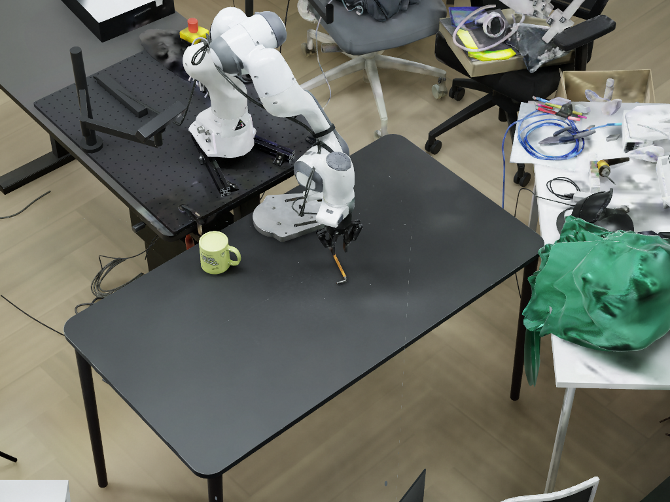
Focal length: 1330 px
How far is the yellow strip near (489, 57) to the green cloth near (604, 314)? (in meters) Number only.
1.61
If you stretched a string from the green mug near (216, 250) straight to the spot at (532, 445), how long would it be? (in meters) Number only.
1.31
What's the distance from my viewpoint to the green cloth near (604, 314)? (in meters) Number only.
3.64
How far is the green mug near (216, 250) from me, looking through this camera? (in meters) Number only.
3.83
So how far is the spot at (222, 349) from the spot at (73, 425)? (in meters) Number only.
0.99
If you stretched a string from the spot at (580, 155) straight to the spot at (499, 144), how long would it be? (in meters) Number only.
1.17
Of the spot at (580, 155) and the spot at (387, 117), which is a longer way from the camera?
spot at (387, 117)
